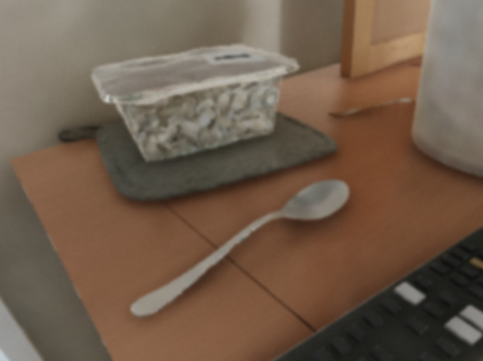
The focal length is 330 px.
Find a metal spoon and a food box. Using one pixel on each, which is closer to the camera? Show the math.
Metal spoon: pixel (313, 209), depth ≈ 24.4 cm
Food box: pixel (200, 67), depth ≈ 29.0 cm
Compare the depths: 24.4 < 29.0
Answer: metal spoon
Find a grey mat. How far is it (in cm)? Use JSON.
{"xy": [300, 146], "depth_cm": 31.7}
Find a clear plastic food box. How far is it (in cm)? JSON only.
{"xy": [251, 92], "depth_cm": 30.7}
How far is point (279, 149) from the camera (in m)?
0.314
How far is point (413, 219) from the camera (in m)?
0.229
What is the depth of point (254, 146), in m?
0.323
